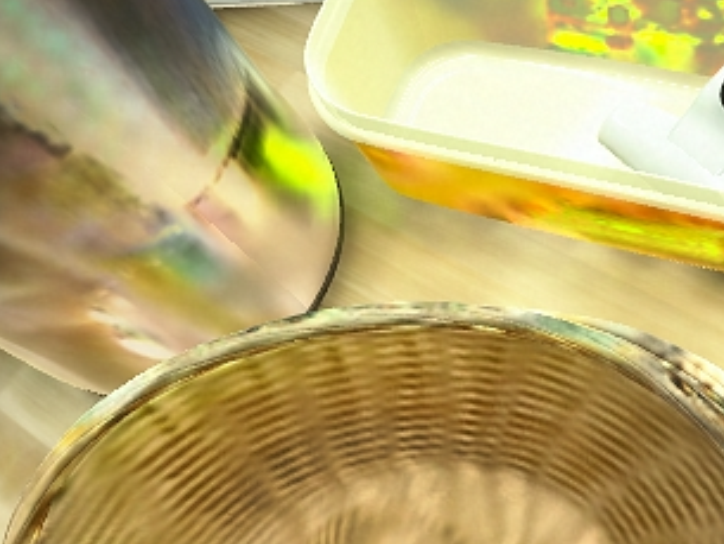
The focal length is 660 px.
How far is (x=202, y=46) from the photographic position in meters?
0.224

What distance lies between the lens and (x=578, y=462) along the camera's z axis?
0.191 m

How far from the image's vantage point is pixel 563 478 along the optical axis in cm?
19.6

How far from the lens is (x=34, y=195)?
19.1cm

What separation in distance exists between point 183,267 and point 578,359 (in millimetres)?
132

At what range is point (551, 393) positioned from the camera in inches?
7.29

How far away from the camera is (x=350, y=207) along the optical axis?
31.6 centimetres

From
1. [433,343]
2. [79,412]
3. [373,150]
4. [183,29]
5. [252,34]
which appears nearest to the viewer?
[433,343]

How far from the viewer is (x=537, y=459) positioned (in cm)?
19.9

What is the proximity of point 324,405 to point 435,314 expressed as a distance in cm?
5.2

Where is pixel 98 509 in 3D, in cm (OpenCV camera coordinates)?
(-7.4, 7.0, 20.7)

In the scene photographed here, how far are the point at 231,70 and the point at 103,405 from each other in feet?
0.375

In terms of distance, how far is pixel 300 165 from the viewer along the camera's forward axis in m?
0.274

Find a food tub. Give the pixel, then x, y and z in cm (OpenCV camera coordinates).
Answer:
(399, 48), at (2.1, -10.5, 32.3)

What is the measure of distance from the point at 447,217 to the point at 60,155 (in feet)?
0.515

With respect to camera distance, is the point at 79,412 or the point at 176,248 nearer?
the point at 176,248

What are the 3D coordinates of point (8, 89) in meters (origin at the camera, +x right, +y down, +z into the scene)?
(-0.077, -0.040, 0.175)

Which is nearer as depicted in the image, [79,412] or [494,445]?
[494,445]
